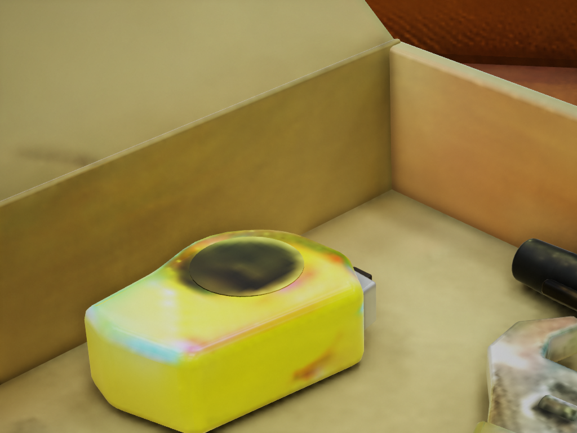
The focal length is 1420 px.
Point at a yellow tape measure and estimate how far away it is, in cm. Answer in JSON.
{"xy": [268, 289], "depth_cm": 36.7}
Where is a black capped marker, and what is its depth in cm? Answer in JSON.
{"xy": [560, 277], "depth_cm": 39.6}
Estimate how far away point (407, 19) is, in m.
0.598
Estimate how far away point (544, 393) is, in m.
0.346
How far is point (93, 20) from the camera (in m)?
0.405
